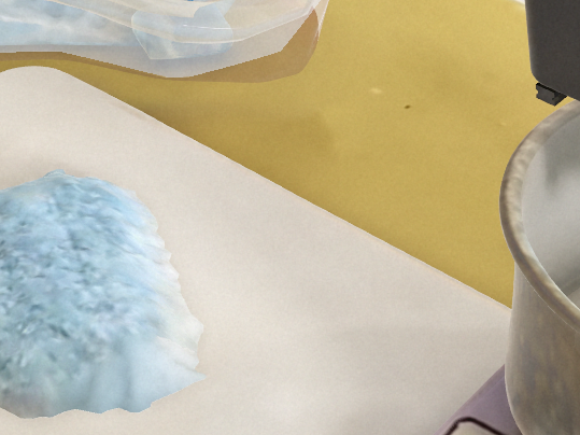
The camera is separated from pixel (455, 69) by 1.061 metres.
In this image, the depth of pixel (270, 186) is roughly 0.974 metres.
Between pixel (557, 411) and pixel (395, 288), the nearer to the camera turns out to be pixel (557, 411).
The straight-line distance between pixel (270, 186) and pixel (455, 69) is 0.130 metres.
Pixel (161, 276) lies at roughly 0.918 metres from the camera.
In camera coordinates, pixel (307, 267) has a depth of 0.929 metres.
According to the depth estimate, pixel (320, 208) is 0.961 metres from the camera.
